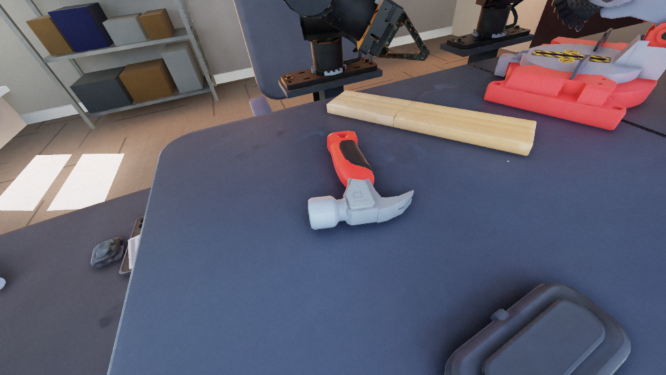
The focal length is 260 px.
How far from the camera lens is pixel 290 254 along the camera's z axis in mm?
238

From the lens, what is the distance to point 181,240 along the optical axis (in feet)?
0.85

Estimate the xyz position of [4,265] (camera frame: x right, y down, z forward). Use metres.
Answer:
(-0.754, 0.179, 0.596)

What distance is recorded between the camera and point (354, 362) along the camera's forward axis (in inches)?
6.74

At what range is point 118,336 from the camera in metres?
0.20

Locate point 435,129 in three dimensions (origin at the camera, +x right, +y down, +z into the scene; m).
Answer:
(0.138, -0.078, 0.349)

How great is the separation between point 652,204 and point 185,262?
439 mm

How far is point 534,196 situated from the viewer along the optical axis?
10.33 inches

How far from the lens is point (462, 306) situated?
19.1cm

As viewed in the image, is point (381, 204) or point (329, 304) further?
point (381, 204)

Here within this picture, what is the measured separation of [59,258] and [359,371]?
77.4 cm

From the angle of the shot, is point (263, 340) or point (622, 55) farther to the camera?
point (622, 55)

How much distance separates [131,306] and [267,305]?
0.379 ft

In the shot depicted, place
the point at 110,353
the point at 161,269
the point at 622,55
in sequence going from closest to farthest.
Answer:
the point at 161,269, the point at 622,55, the point at 110,353

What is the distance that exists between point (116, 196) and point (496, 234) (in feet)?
6.04

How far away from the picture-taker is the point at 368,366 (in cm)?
16.9

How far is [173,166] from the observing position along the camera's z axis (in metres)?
0.36

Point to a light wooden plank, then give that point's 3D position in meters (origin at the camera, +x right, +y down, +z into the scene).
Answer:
[497, 138], at (0.199, -0.059, 0.314)
